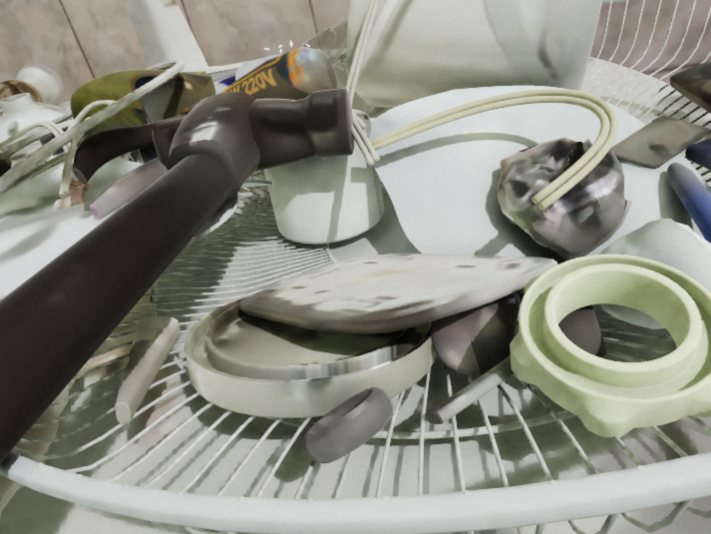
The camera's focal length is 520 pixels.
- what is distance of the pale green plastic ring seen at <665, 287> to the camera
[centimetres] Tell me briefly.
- 13.3 cm.
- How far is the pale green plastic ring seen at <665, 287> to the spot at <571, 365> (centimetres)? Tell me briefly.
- About 3.3 cm, straight-line.
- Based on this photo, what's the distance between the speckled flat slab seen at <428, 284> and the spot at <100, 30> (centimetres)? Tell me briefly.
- Best guess: 94.3 cm.
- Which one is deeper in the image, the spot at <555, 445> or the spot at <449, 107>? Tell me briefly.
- The spot at <449, 107> is deeper.
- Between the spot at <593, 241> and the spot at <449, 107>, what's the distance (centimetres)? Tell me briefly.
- Roughly 12.3 cm in a straight line.
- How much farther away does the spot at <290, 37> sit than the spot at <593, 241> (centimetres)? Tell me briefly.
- Roughly 66.7 cm farther from the camera.
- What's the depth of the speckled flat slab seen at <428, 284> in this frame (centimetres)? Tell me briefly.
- The camera is 17.5 cm from the speckled flat slab seen at <428, 284>.
